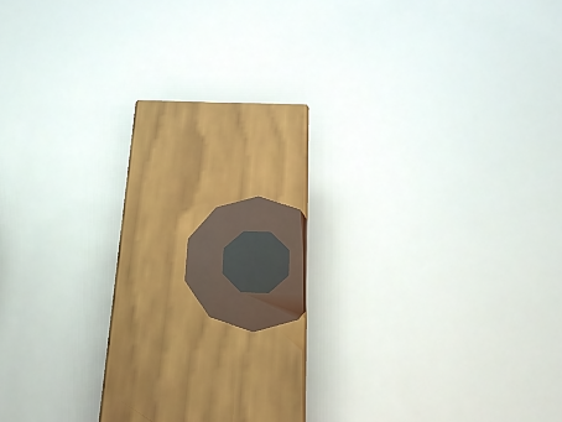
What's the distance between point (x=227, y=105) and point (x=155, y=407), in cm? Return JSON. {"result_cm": 4.6}
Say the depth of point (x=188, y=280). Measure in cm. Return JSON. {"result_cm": 11.8}
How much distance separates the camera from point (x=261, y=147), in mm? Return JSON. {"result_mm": 127}
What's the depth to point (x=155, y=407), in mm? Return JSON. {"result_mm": 110}
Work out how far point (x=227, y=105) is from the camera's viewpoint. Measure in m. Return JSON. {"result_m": 0.130}
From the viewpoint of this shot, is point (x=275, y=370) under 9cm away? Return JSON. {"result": false}
